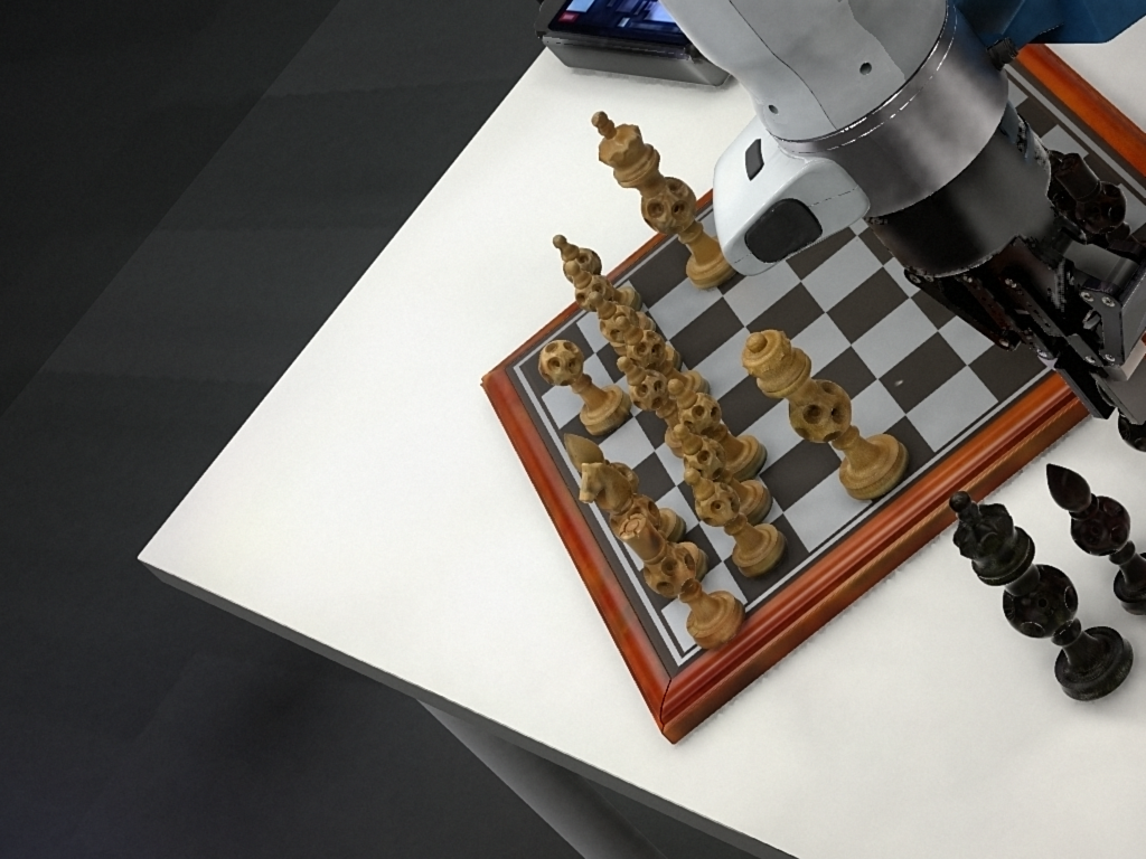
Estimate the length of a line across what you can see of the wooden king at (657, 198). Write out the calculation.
Real span ≈ 2.8 cm
Edge pixels: (641, 211), (682, 180)
Span in the image = √((682 − 641)² + (211 − 180)²) = 51 px
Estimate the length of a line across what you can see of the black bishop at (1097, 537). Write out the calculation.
Real span ≈ 2.5 cm
Edge pixels: (1078, 547), (1130, 522)
Span in the image = √((1130 − 1078)² + (547 − 522)²) = 58 px
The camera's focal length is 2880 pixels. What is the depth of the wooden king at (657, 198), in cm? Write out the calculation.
Depth = focal length × real span / span in the image = 2880 × 2.8 / 51 = 158.1 cm
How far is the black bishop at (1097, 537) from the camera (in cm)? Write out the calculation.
Depth = focal length × real span / span in the image = 2880 × 2.5 / 58 = 124.1 cm
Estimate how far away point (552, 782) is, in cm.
196.4
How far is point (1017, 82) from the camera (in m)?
1.561
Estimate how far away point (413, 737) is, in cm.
284.4
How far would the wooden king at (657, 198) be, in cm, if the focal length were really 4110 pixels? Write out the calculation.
Depth = focal length × real span / span in the image = 4110 × 2.8 / 51 = 225.6 cm
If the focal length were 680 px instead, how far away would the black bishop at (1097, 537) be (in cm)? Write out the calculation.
Depth = focal length × real span / span in the image = 680 × 2.5 / 58 = 29.3 cm
